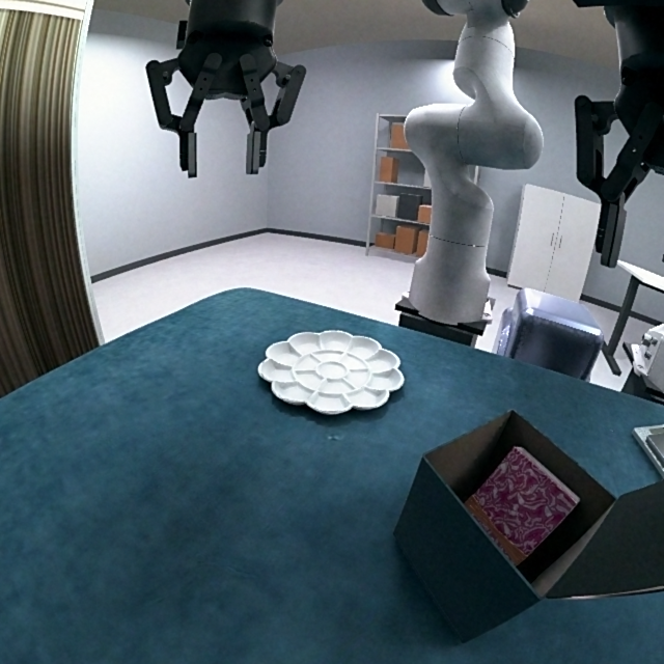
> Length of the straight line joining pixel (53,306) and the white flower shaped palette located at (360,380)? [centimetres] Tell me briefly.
Best guess: 101.8 centimeters.
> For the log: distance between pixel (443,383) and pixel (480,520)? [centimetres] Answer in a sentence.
My estimate is 23.1 centimeters.
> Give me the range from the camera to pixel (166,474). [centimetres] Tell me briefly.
Depth: 24.3 centimeters.
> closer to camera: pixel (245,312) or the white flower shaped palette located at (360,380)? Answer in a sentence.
Pretty sure it's the white flower shaped palette located at (360,380).
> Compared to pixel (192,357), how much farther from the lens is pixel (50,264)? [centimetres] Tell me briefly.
by 32.8 centimeters
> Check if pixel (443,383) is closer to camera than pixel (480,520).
Nope.
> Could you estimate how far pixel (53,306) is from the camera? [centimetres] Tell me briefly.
Looks like 78.3 centimeters.
